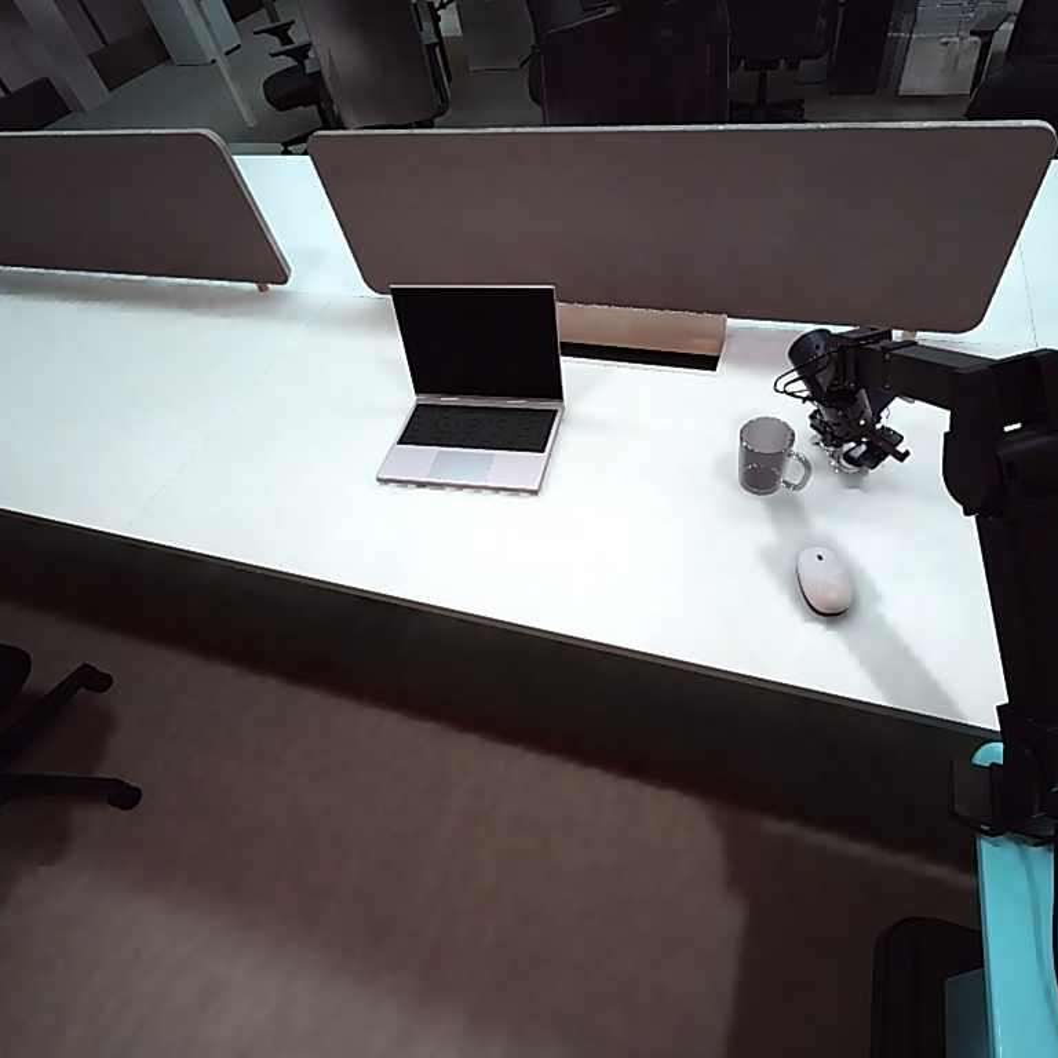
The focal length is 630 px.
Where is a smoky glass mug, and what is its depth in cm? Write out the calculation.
Pixel: (776, 440)
Opposite edges: (774, 417), (774, 492)
Size in pixels = 492 - 417 = 75 px
Real size ≈ 10.9 cm
Distance = focal length * real size / size in pixels = 630 * 10.9 / 75 = 91.6 cm
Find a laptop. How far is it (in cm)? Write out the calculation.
Pixel: (462, 441)
Opposite edges: (466, 488), (481, 286)
Size in pixels = sqrt((481 - 466)^2 + (488 - 286)^2) = 203 px
Real size ≈ 32.4 cm
Distance = focal length * real size / size in pixels = 630 * 32.4 / 203 = 100.6 cm
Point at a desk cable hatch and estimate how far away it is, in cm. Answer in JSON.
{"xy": [650, 334], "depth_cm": 120.8}
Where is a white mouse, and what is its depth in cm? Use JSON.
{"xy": [821, 569], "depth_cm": 80.9}
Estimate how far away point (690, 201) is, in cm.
103.0
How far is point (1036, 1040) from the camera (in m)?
0.54
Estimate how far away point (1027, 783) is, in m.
0.56
